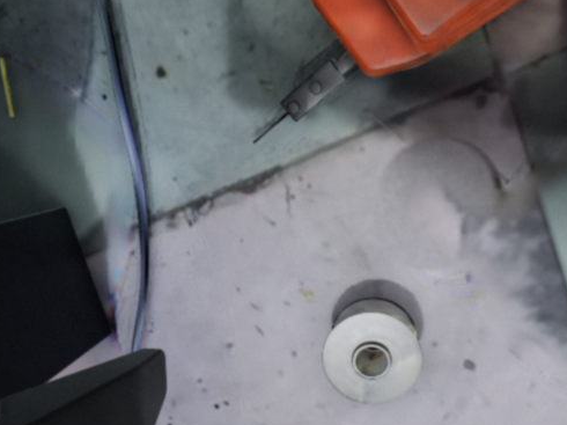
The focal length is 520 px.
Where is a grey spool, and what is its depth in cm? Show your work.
Pixel: (355, 360)
Endpoints: (372, 297), (372, 404)
Span in the image = 404 - 297 = 107 px
Real span ~ 5.5 cm
Depth = focal length * real span / span in the image = 520 * 5.5 / 107 = 26.7 cm
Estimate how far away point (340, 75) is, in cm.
22.1
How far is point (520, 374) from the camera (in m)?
0.281
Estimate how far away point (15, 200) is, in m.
0.283
